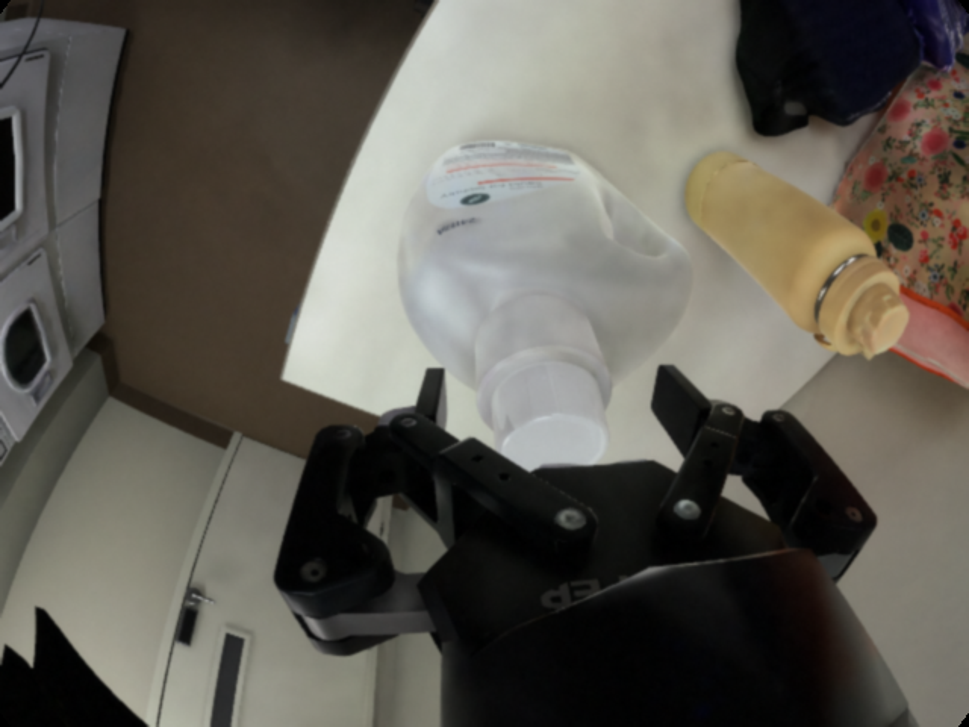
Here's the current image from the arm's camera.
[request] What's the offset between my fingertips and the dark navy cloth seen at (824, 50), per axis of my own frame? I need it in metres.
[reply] 0.266 m to the right / 0.242 m up / 0.122 m forward
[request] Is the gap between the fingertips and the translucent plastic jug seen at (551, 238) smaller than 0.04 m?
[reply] no
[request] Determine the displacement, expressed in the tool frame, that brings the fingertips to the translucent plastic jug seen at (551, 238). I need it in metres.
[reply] 0.007 m to the right / 0.051 m up / 0.048 m forward
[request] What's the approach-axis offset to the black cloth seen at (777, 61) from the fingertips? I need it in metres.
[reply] 0.167 m
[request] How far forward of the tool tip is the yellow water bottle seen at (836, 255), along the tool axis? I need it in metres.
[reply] 0.045 m
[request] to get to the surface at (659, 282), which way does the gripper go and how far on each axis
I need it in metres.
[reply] 0.064 m to the right / 0.033 m up / 0.040 m forward
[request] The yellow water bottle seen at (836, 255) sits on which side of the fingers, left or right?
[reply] right
